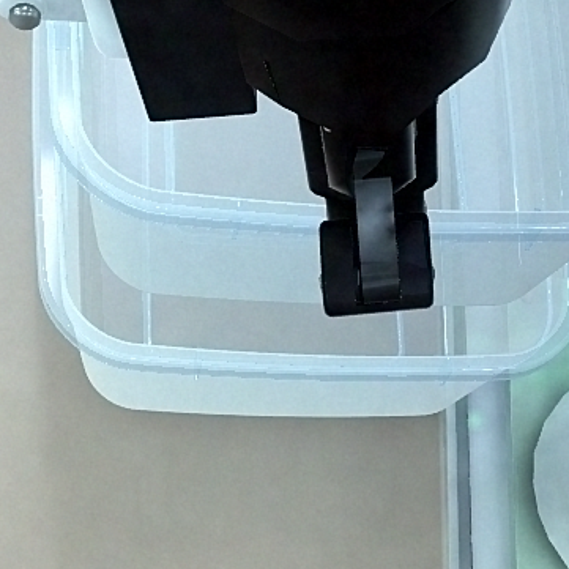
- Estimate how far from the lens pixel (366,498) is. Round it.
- The depth is 65 centimetres.
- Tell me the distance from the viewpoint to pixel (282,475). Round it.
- Around 65 centimetres.
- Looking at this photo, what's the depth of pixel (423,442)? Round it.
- It's 67 centimetres away.
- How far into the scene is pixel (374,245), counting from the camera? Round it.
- 37 centimetres or so.
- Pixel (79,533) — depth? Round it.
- Around 62 centimetres.
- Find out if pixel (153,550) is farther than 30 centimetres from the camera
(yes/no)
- Yes.
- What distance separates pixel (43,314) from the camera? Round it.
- Around 66 centimetres.
